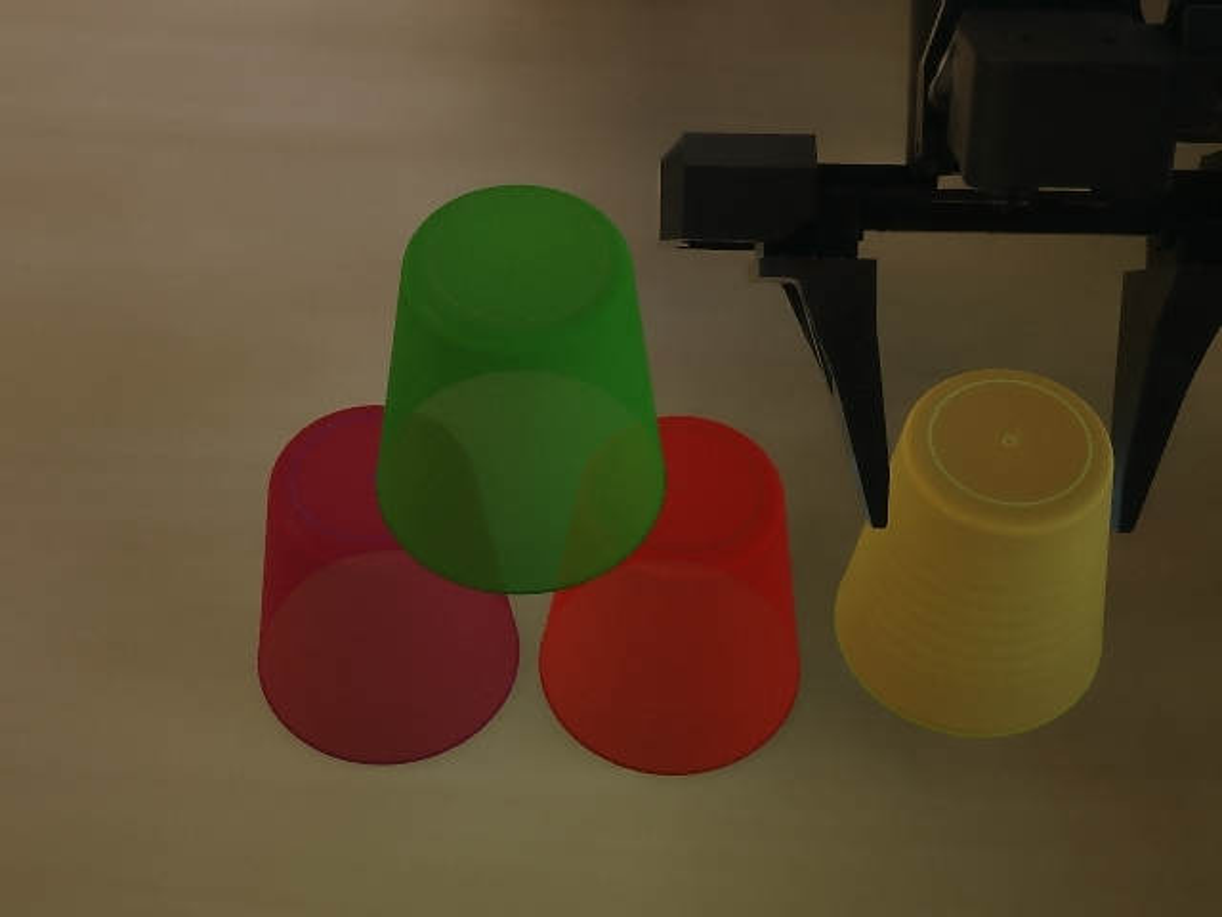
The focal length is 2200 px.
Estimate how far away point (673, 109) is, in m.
0.794
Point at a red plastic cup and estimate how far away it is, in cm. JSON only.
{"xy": [669, 679], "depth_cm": 59.0}
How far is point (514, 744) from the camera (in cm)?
62.5
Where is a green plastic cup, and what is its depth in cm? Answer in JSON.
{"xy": [470, 405], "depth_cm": 51.4}
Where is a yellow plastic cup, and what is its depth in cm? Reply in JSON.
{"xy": [991, 467], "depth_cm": 56.0}
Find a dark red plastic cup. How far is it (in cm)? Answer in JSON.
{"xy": [394, 660], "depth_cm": 58.9}
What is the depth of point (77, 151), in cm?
77.4
